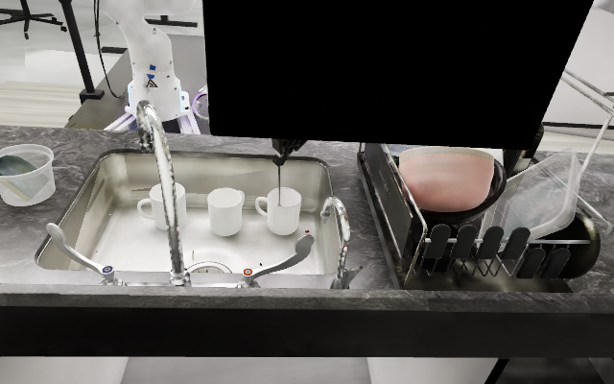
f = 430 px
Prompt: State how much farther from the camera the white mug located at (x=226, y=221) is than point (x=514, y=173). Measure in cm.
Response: 18.1 cm

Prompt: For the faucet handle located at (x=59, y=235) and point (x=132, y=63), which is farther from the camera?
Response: point (x=132, y=63)

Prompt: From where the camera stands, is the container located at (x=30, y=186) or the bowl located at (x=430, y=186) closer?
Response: the bowl

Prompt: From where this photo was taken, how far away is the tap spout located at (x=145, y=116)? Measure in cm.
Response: 54.0 cm

